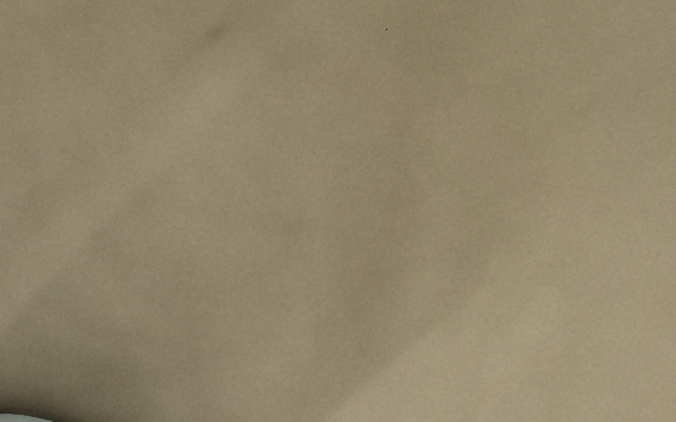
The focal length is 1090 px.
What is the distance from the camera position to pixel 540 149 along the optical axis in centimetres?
29.2

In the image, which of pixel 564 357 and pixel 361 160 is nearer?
pixel 361 160

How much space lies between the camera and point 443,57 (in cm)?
27.9

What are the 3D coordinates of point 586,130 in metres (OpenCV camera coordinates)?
(0.067, -0.022, 0.292)

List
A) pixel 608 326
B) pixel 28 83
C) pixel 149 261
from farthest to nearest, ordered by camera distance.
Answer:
pixel 608 326 → pixel 149 261 → pixel 28 83

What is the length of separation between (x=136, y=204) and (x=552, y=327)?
0.406 feet

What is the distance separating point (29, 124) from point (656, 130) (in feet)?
0.542

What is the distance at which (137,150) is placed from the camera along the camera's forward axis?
277 mm

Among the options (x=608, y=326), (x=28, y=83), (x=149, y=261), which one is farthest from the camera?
(x=608, y=326)

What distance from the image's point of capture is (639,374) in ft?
1.065

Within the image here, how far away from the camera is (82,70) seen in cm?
26.7

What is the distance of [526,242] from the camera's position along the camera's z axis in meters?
0.302

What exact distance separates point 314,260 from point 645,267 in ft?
0.314

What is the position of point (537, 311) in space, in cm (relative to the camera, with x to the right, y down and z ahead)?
(5.7, 2.9, 31.1)

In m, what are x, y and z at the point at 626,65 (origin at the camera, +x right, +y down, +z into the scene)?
(0.076, -0.039, 0.287)

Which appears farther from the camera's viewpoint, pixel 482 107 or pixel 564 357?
pixel 564 357

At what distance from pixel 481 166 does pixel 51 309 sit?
12.1 cm

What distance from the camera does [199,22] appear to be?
0.874 ft

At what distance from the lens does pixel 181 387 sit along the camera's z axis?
0.304 metres

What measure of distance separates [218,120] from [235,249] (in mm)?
36

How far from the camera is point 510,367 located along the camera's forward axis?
1.041 feet

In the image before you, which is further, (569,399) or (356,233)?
(569,399)

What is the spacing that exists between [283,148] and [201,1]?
43 millimetres
